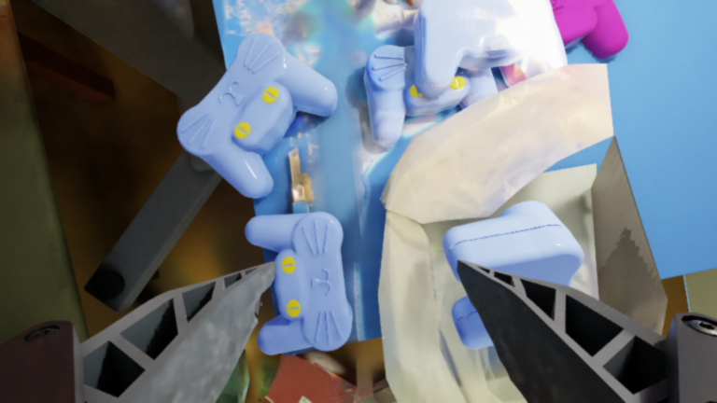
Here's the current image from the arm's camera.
camera to the blue toy at column 320, row 275 distance pls
Reply in plain English.

In this image, the depth of the blue toy at column 320, row 275 is roughly 0.264 meters.

How far is it from the blue toy at column 320, row 275 over to the spot at column 453, row 188? Reply in plain English.

The segment joining the blue toy at column 320, row 275 and the spot at column 453, row 188 has a length of 0.130 meters.

Which one is more distant from the lens: the spot at column 525, row 118 or the spot at column 118, row 274? Reply in plain English.

Of the spot at column 525, row 118 and the spot at column 118, row 274, the camera is farther from the spot at column 118, row 274.

I'm trying to figure out if the spot at column 610, row 210 or the spot at column 453, row 188 is closer to the camera. Which? Reply in plain English.

Weighing the spot at column 610, row 210 against the spot at column 453, row 188 for camera distance, the nearer is the spot at column 453, row 188.

Tell me if the spot at column 415, row 355 is nearer to the camera than 0.19 meters.

Nope.

Camera-to-spot at column 187, row 308 range? Reply in plain English.

From the viewpoint of this photo, the spot at column 187, row 308 is 0.081 meters away.

How far apart, point to point, are the spot at column 415, row 355 and the spot at column 650, row 289? Reply in plain English.

The estimated distance from the spot at column 650, row 289 to the spot at column 415, row 355 is 0.200 meters.

